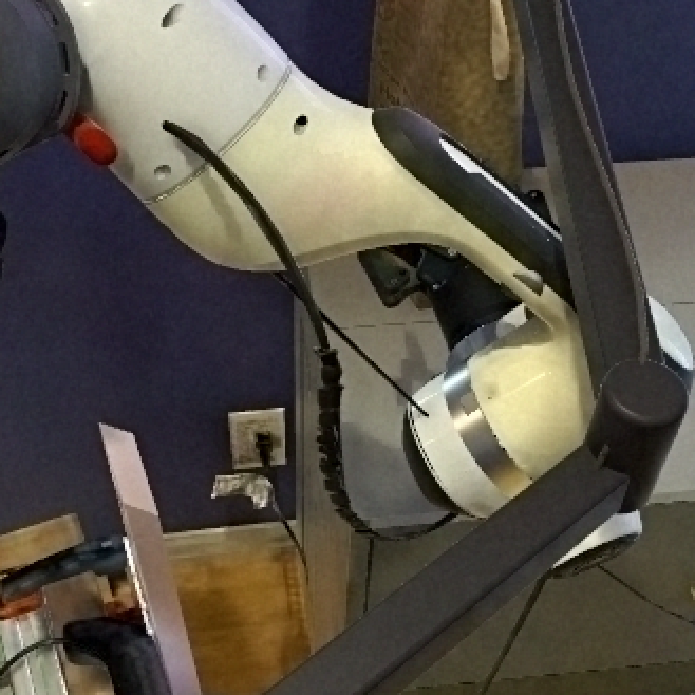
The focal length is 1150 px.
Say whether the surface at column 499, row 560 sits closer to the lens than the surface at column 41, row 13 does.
yes
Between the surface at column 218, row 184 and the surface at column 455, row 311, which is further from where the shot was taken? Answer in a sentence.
It's the surface at column 455, row 311.
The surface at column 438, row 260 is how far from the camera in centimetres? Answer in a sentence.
The surface at column 438, row 260 sits about 88 centimeters away.
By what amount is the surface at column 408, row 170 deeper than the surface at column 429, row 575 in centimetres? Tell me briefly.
Estimated 24 centimeters.
